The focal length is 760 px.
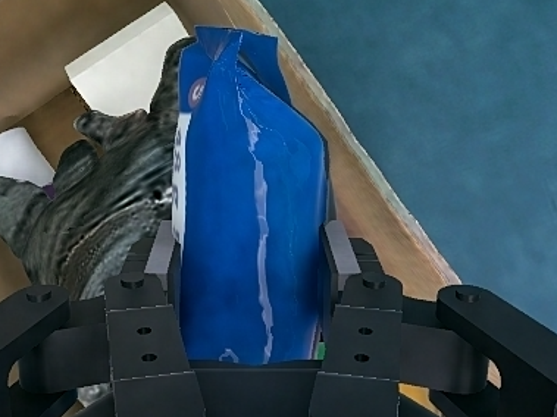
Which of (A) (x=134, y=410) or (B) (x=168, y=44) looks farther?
(B) (x=168, y=44)

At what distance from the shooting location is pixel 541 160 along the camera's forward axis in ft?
1.258

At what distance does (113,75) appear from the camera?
12.50 inches

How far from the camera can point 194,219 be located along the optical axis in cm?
17.9

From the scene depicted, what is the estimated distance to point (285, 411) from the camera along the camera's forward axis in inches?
4.70

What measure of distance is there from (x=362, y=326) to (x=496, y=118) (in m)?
0.273

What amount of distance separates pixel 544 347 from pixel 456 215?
0.248m

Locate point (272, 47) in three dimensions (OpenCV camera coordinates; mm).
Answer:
(-2, -44, 207)

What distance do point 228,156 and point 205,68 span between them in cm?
2.3

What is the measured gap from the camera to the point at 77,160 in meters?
0.309

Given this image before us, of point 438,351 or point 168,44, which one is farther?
point 168,44

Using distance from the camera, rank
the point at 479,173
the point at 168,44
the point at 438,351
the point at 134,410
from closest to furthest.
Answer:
the point at 134,410
the point at 438,351
the point at 168,44
the point at 479,173

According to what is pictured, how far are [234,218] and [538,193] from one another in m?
0.253

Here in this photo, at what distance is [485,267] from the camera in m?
0.383

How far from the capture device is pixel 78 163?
0.307 m

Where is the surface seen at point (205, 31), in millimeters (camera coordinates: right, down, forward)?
(-18, -42, 180)

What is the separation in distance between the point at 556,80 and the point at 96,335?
302 millimetres

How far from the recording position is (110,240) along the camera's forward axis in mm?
264

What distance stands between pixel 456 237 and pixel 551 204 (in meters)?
0.050

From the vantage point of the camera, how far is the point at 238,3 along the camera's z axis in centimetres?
22.4

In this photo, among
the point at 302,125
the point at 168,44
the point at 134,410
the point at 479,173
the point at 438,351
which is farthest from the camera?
the point at 479,173

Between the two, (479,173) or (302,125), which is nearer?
(302,125)

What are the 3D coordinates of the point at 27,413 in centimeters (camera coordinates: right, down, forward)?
(-4.9, 4.0, 14.8)
